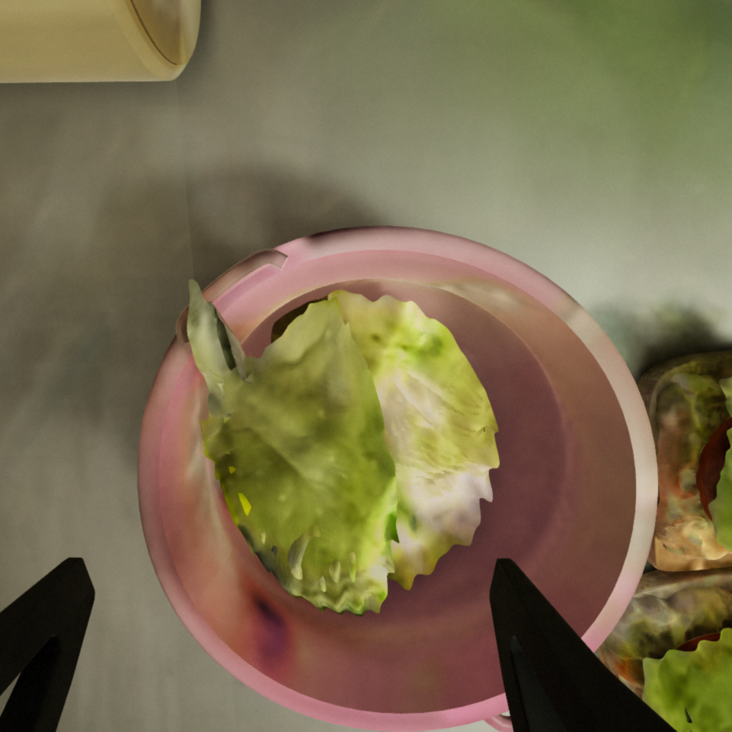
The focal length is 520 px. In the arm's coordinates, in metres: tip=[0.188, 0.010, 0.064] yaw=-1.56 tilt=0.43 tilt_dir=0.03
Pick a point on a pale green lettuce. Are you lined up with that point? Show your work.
Pale green lettuce: at (333, 552)
Where the gripper would land: (311, 472)
Error right in the picture ≈ 0.008 m
Error up in the picture ≈ -0.031 m
Picture right, in the arm's axes = (cos(yaw), sin(yaw)) = (cos(-1.56), sin(-1.56)) = (0.011, -1.000)
Picture up, in the arm's axes = (-sin(yaw), cos(yaw)) = (1.000, 0.011)
Move = error right × picture right + error up × picture up = 0.008 × (0.011, -1.000) + (-0.031) × (1.000, 0.011) = (-0.031, -0.008) m
New position = tip + move = (0.188, 0.010) + (-0.031, -0.008) = (0.157, 0.002) m
Length of the move = √((-0.031)² + (-0.008)²) = 0.032 m
Lined up (within 0.02 m)? 0.032 ≥ 0.02, so no
